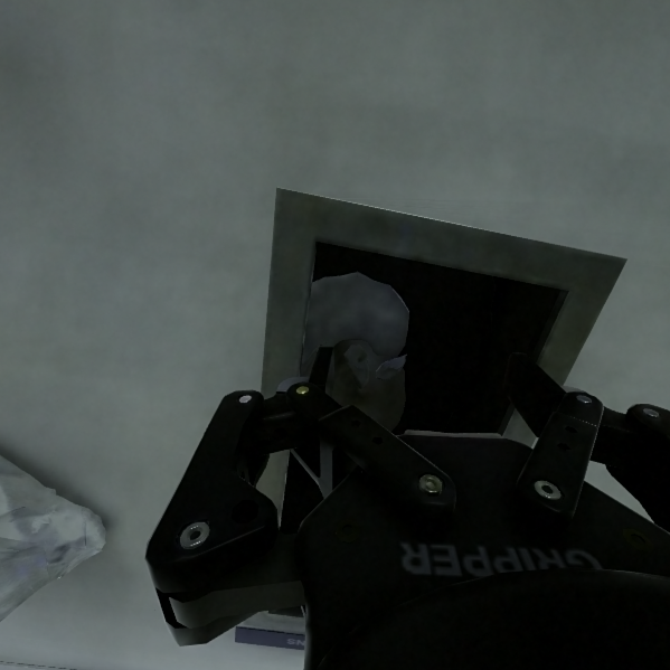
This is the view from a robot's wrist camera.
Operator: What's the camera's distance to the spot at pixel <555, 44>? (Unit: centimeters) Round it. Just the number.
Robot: 11
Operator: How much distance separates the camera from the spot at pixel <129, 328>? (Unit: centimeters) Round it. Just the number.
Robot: 18
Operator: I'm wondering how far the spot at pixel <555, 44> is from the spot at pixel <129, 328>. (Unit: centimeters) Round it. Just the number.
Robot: 23
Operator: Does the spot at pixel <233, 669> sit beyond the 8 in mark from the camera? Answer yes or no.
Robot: Yes.
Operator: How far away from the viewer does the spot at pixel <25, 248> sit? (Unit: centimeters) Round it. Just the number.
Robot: 17
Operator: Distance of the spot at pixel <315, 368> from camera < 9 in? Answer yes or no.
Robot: Yes.
